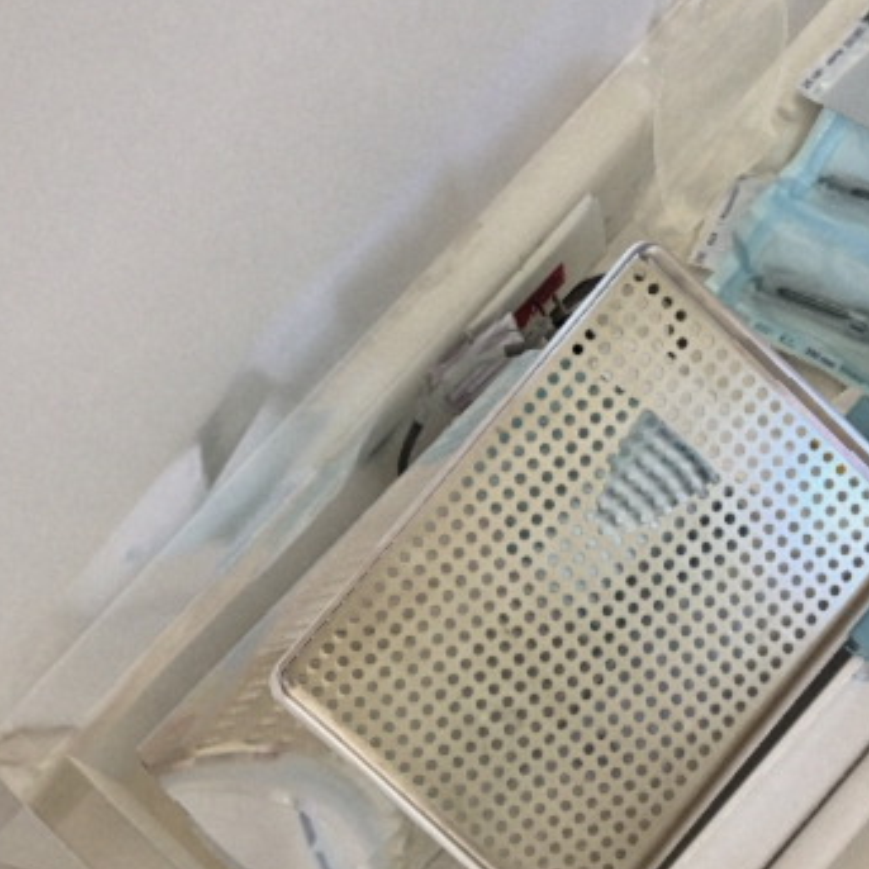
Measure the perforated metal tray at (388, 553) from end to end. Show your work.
True span ≈ 30.6 cm
Edge pixels: (417, 825), (797, 374)
Span in the image = √((797 - 417)² + (825 - 374)²) = 590 px
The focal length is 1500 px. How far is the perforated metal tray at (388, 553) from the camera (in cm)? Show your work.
Depth = focal length × true span / span in the image = 1500 × 30.6 / 590 = 77.8 cm
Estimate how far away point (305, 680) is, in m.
0.776
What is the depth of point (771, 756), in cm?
78.0
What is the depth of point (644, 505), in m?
0.769
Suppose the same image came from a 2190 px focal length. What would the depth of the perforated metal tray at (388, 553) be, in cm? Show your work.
Depth = focal length × true span / span in the image = 2190 × 30.6 / 590 = 113.6 cm
